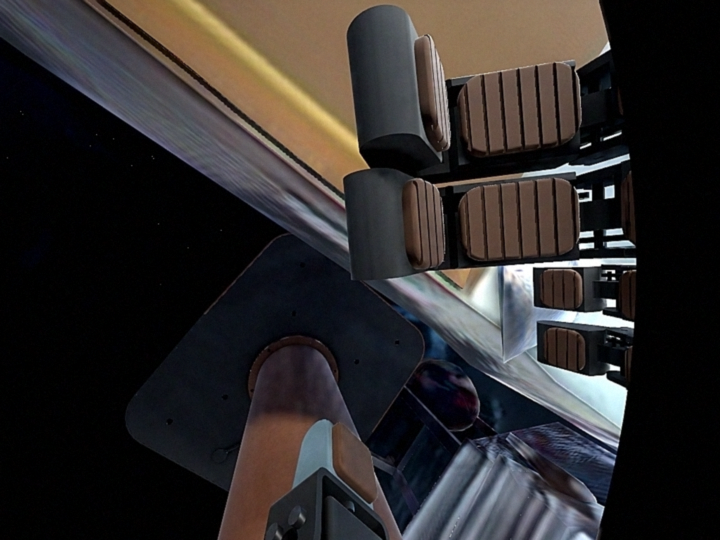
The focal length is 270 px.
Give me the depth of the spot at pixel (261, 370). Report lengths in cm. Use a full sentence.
Measured from the camera, the spot at pixel (261, 370) is 54.3 cm away.
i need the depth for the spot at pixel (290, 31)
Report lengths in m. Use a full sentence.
The estimated depth of the spot at pixel (290, 31) from the camera is 0.128 m.
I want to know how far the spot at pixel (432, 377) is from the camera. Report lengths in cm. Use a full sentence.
The spot at pixel (432, 377) lies at roughly 86.1 cm from the camera.
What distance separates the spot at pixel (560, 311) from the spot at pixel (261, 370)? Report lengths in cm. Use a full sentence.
The direct distance between the spot at pixel (560, 311) and the spot at pixel (261, 370) works out to 52.8 cm.
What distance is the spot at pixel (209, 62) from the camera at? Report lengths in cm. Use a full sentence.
In camera coordinates, the spot at pixel (209, 62) has a depth of 12.0 cm.
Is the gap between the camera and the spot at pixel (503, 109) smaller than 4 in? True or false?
true
